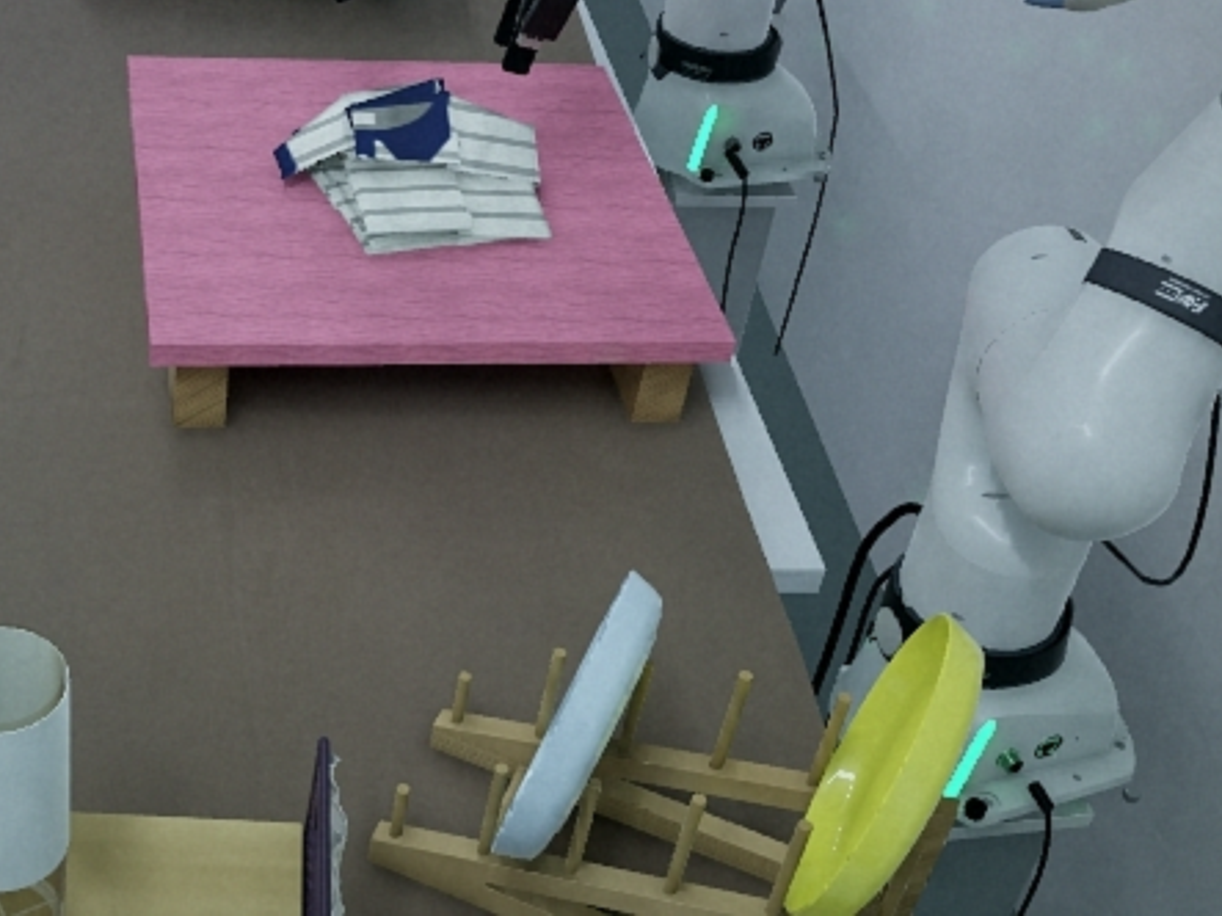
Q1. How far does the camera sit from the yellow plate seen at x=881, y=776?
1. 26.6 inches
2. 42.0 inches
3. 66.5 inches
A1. 2.

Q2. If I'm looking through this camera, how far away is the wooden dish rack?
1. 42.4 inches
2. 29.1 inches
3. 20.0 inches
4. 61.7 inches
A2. 1.

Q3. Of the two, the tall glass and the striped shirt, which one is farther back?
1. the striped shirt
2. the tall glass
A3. 1.

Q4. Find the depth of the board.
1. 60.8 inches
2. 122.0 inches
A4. 1.

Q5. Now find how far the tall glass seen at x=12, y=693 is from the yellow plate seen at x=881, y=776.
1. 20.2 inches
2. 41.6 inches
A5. 1.

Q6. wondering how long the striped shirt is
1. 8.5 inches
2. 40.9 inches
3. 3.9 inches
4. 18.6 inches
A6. 1.

